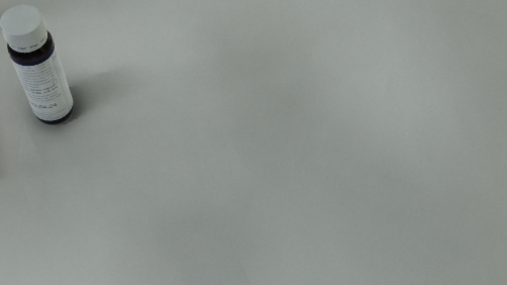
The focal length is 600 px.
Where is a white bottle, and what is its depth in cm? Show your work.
Location: (43, 93)
Opposite edges: (23, 86), (64, 72)
Size in the image = sqrt((64 - 23)^2 + (86 - 72)^2) = 43 px
True size ≈ 2.4 cm
Depth = focal length * true size / size in the image = 600 * 2.4 / 43 = 33.5 cm
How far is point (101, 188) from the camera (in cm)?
33.8
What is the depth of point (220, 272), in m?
0.310
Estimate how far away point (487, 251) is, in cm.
31.1
